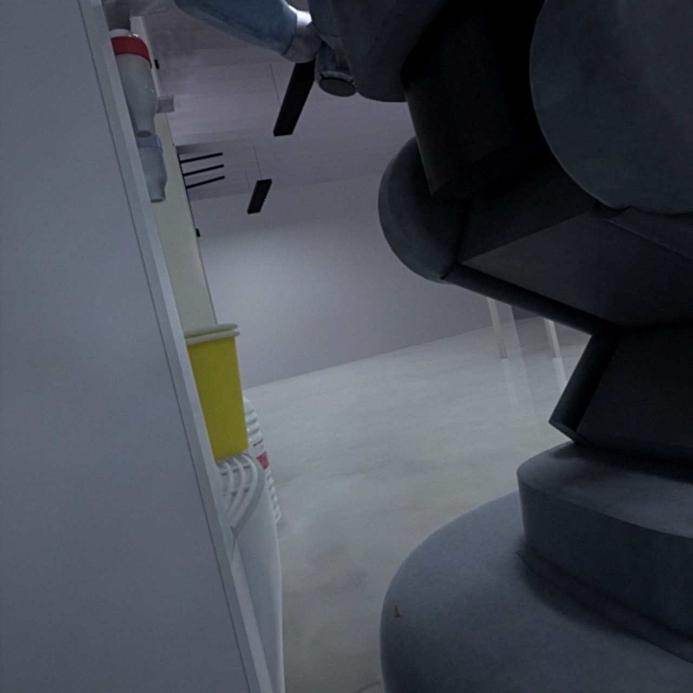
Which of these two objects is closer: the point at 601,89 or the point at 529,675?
the point at 601,89

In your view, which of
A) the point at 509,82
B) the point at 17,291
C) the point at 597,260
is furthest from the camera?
the point at 597,260

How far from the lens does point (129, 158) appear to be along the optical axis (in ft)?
0.56

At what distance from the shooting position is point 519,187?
35.5 cm

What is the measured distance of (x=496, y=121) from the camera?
0.29 metres

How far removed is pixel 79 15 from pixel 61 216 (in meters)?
0.07

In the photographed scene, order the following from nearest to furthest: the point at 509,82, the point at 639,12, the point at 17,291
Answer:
the point at 17,291, the point at 639,12, the point at 509,82

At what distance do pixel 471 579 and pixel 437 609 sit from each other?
4.4cm

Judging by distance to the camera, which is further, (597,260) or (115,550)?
(597,260)

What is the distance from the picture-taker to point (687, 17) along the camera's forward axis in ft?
0.71

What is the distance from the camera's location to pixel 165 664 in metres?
0.16

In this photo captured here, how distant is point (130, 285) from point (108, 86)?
68mm

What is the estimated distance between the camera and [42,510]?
155mm

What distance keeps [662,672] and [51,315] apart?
0.35m

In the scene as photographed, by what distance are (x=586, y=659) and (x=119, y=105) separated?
38.0 cm

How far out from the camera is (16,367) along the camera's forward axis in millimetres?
154

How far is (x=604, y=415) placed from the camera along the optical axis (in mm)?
421

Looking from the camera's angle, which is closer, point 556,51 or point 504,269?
point 556,51

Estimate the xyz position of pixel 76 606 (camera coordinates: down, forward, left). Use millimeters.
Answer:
(82, 157, 85)

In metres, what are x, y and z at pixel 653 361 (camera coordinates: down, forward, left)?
(0.012, 0.410, -0.255)

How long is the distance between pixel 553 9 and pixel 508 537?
16.63 inches

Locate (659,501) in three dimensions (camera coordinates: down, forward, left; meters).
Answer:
(0.100, 0.320, -0.202)

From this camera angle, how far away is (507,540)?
1.540 feet
